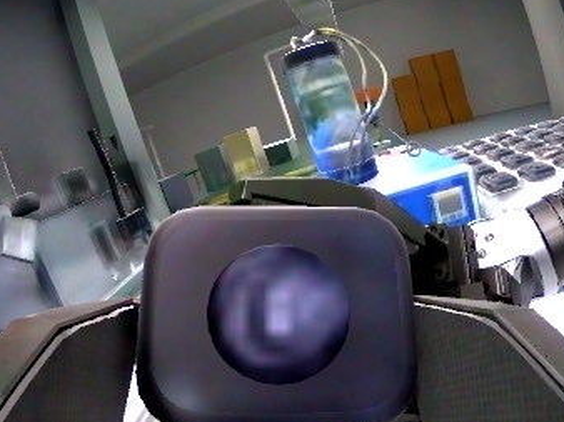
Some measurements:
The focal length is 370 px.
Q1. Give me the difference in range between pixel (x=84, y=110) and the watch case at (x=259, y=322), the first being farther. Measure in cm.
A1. 70.3 cm

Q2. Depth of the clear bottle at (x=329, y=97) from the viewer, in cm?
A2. 42.2 cm

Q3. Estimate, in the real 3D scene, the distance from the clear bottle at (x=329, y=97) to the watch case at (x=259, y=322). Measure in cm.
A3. 40.0 cm

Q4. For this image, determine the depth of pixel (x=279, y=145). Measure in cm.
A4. 125.8 cm

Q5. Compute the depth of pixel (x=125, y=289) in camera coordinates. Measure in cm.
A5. 65.9 cm

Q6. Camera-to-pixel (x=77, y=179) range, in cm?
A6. 65.2 cm

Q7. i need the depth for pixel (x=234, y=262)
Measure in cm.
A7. 6.1 cm

